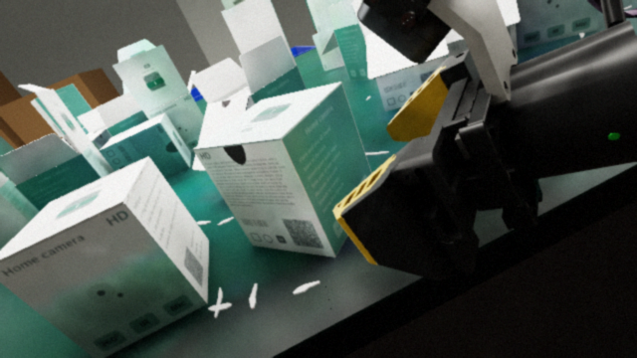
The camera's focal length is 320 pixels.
Question: Estimate the camera's range to the open white box at (137, 60). (in centimeters)
Answer: 53.3 cm

Question: distance from camera to the surface at (134, 73)? (in centimeters)
Answer: 53.8 cm

Question: In terms of distance to the camera, which is greater: the surface at (268, 253) or the surface at (45, 92)?
Answer: the surface at (45, 92)

Question: So how far away from us is the surface at (178, 234) in this picture? (in centimeters)
Answer: 25.2 cm

Question: Measure how far the open white box at (137, 60) and the surface at (45, 92) are from each other. (in centimeters)
Answer: 14.7 cm

Question: Tell me the distance from the camera to the surface at (117, 233). (in centimeters)
Answer: 20.1 cm

